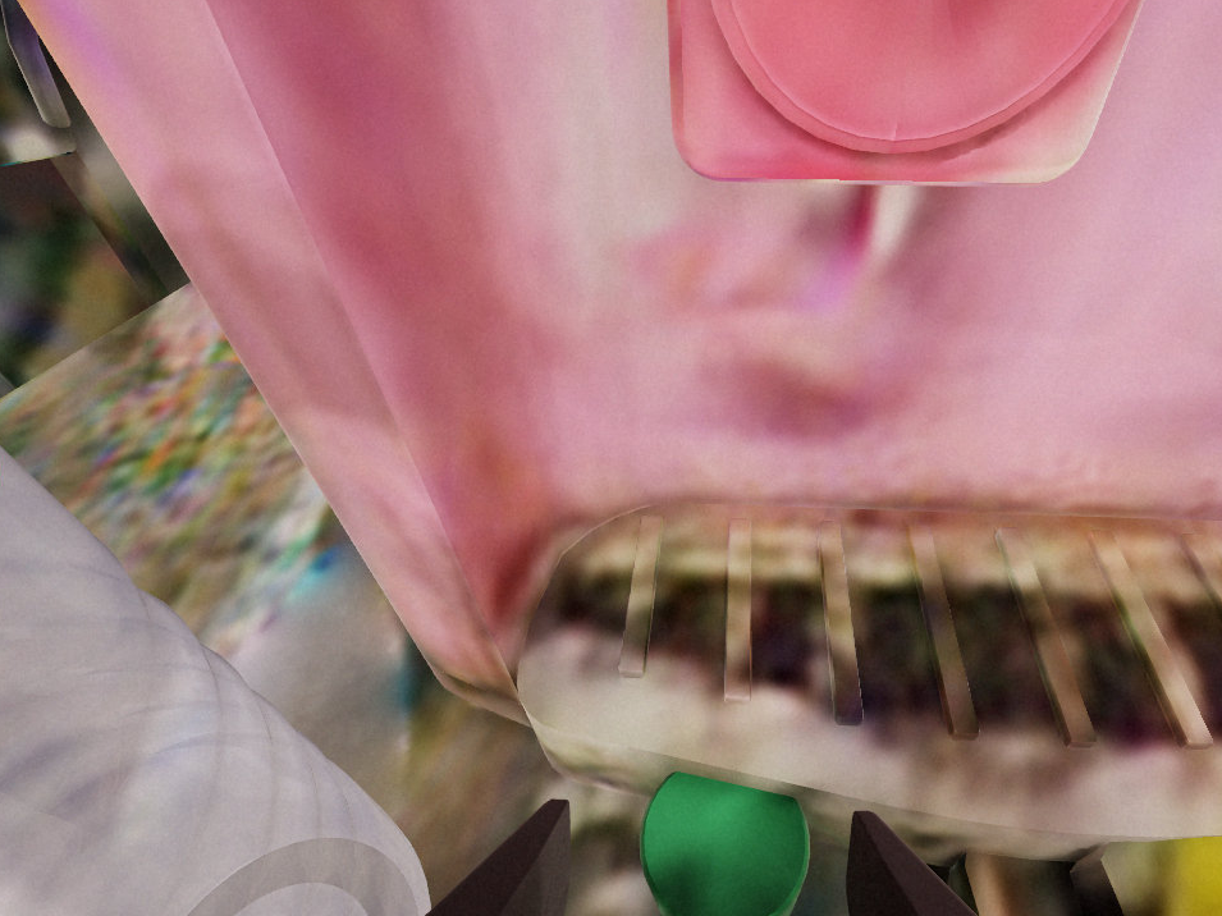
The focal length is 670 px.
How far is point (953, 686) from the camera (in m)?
0.124
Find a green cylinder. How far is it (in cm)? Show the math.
Location: (712, 842)
Endpoints: (639, 843), (809, 843)
Size in the image = 809 - 639 = 170 px
True size ≈ 2.9 cm
Distance from the camera = focal length * true size / size in the image = 670 * 2.9 / 170 = 11.4 cm
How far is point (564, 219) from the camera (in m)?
0.104
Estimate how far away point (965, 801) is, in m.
0.113
